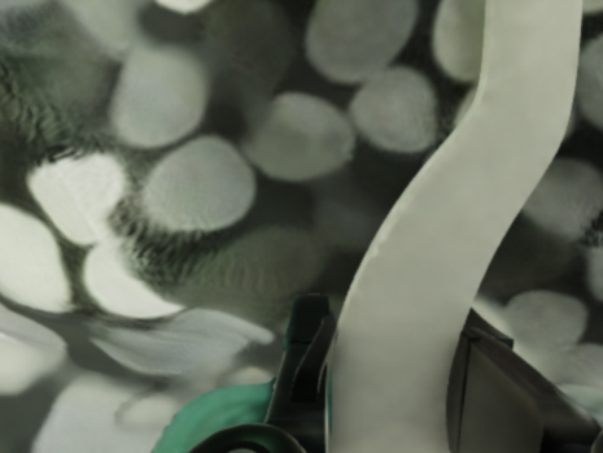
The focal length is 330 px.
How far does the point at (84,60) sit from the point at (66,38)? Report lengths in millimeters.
7 millimetres
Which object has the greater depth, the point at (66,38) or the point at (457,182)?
The point at (66,38)
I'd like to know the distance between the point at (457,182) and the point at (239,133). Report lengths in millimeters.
75 millimetres
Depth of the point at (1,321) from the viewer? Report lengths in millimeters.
112 millimetres
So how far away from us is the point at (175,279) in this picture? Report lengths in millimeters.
98 millimetres
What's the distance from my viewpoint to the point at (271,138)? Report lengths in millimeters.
104 millimetres
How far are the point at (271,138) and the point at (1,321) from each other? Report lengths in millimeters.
102 millimetres
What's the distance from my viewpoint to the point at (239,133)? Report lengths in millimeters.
104 millimetres
